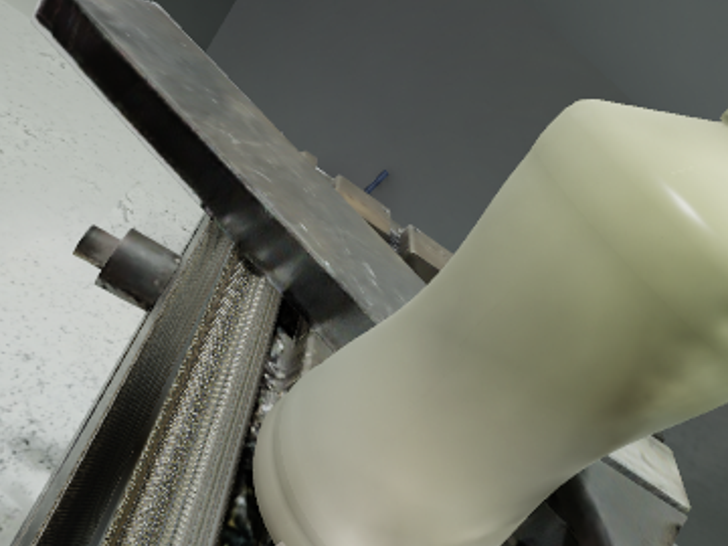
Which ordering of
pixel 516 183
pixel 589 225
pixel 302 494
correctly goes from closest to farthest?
pixel 589 225 < pixel 516 183 < pixel 302 494

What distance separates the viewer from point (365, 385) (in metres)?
0.158

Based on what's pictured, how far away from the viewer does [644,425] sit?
0.129m

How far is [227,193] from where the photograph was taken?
10.12 inches

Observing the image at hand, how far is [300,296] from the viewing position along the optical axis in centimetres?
25.2

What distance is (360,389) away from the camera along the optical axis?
15.8 centimetres

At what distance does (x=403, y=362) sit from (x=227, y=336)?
0.098 m

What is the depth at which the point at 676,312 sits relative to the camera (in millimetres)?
108

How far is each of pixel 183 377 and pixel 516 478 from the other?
11.4cm

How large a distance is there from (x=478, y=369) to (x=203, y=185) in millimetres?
171

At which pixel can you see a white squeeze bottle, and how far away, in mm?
(621, 255), 111 mm

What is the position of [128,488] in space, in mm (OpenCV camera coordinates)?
(-62, 57, 157)

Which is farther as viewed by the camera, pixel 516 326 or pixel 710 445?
pixel 710 445

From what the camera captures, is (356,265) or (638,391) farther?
(356,265)

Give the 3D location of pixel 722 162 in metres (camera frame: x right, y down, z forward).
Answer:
(0.074, -0.023, 0.115)

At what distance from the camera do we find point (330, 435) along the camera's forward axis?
158 millimetres

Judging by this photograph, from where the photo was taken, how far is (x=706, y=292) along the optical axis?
105 millimetres

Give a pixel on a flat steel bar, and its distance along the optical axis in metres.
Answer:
[219, 148], 0.257 metres

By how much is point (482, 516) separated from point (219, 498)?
0.075 m
